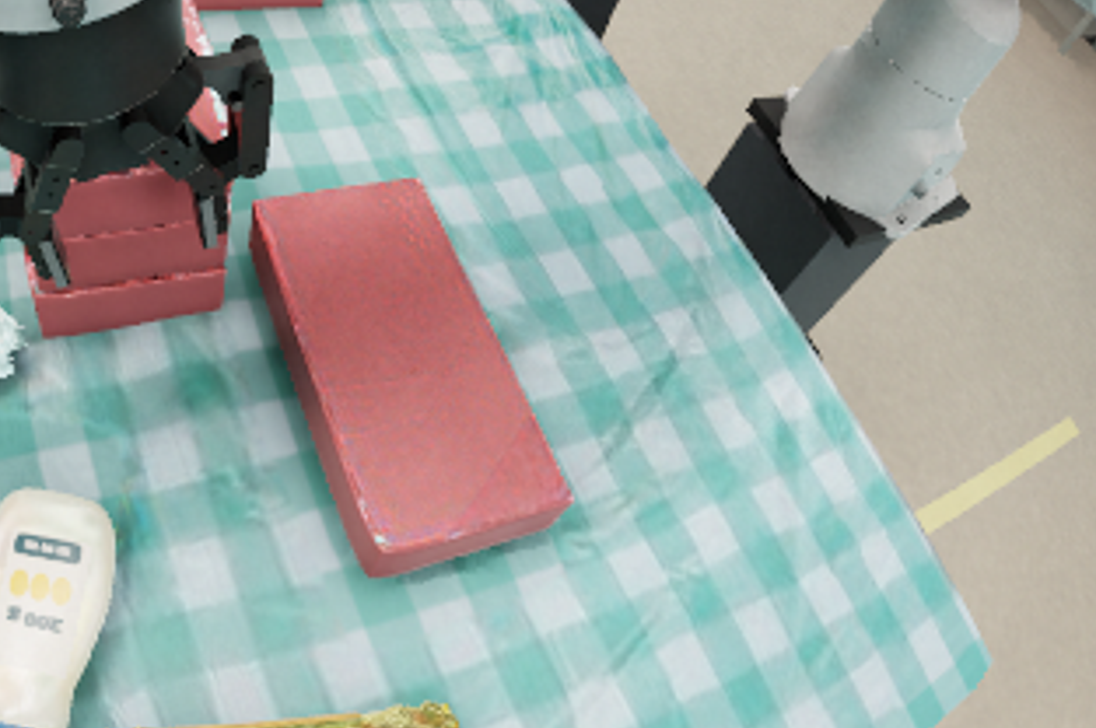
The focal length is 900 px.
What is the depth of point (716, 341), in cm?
62.7
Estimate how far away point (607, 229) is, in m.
0.666
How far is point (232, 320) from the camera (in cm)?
53.4
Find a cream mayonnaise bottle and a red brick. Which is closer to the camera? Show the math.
Cream mayonnaise bottle: pixel (43, 589), depth ≈ 37.5 cm
Red brick: pixel (439, 418), depth ≈ 48.2 cm
Comparison: 37.5 < 48.2
Closer to the camera: cream mayonnaise bottle
